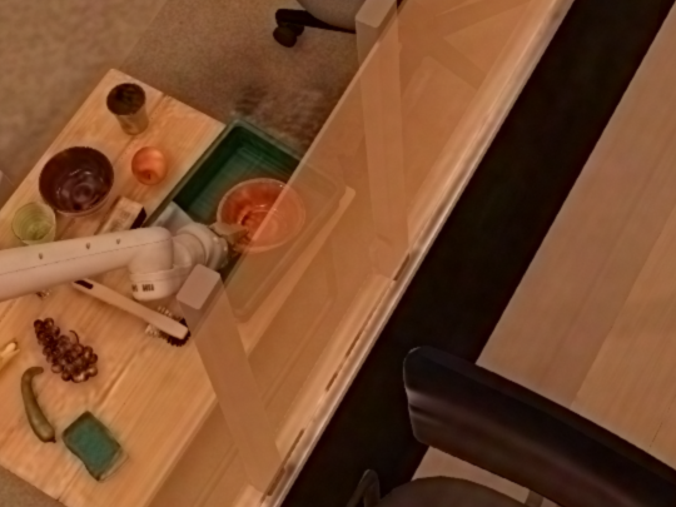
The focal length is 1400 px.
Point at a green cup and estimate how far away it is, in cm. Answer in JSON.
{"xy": [34, 214], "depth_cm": 269.2}
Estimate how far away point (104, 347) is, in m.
2.591
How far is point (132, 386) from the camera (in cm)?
255.2
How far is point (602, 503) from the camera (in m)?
2.086
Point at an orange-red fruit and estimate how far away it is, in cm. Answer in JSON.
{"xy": [150, 159], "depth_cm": 266.5}
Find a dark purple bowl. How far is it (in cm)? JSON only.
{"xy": [87, 183], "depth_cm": 273.6}
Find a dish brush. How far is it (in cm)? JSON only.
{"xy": [160, 323], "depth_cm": 256.1}
